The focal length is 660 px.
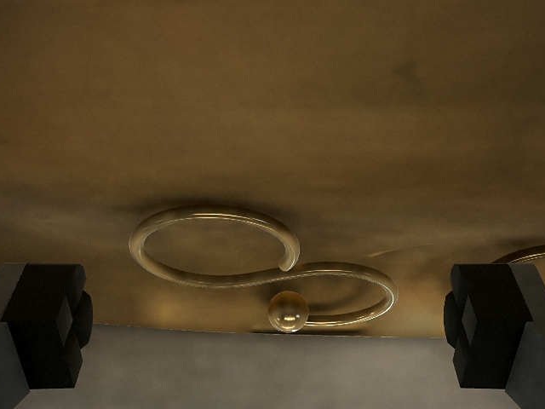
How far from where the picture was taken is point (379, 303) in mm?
166

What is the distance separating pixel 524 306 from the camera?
0.114 meters

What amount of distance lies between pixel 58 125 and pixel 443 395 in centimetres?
11.9

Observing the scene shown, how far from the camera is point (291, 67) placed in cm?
9.4

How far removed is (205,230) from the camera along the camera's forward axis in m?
0.147

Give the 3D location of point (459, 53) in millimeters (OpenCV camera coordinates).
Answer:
(26, -21, 91)

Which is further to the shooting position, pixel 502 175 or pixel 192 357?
pixel 192 357

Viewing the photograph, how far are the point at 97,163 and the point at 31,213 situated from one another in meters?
0.038

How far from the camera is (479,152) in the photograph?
0.364 feet

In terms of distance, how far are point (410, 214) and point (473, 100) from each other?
3.5cm

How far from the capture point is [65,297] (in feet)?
0.385

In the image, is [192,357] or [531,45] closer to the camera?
[531,45]

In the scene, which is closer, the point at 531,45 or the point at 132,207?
the point at 531,45

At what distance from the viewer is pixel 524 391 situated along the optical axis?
0.117 m

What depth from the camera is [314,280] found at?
175mm

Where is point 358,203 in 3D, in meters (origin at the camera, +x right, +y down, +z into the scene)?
(0.016, 0.000, 0.125)

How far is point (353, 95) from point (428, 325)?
3.97 inches

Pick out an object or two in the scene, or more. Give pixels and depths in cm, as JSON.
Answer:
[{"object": "metal hook", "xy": [283, 305], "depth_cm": 16.6}, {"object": "curved metal wire", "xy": [523, 257], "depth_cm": 15.3}]
